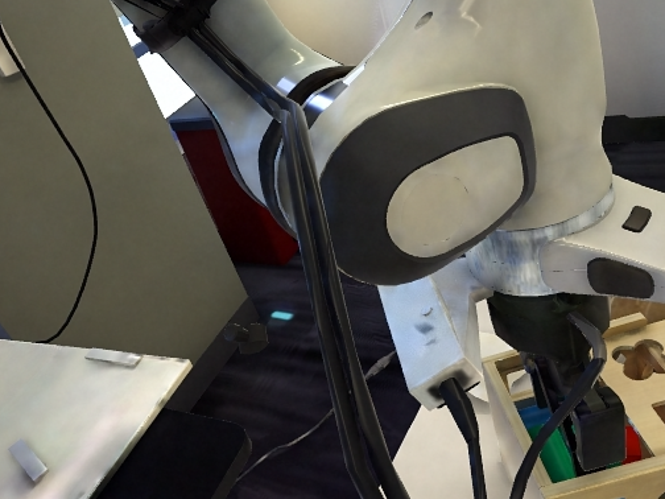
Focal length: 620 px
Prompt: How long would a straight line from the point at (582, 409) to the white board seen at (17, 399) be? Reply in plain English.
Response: About 0.548 meters, straight-line.

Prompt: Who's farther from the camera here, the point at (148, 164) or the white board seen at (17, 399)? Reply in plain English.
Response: Probably the point at (148, 164).

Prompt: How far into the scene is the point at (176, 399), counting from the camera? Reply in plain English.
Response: 1.815 meters, roughly.

